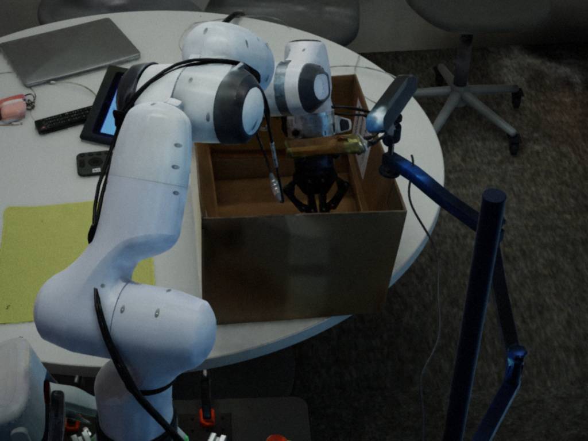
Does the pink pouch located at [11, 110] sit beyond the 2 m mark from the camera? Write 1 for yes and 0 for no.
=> 1
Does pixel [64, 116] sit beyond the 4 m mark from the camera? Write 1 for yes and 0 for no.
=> 0
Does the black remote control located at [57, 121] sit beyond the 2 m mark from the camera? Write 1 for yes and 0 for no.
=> 1
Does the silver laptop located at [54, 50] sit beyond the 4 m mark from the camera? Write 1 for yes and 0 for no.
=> 0
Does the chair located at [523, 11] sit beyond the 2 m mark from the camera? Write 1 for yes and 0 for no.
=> 1
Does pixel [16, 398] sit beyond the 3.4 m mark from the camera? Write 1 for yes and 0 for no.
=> 0
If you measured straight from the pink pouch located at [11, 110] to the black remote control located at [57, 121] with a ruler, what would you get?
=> 0.12 m
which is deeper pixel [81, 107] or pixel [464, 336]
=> pixel [81, 107]
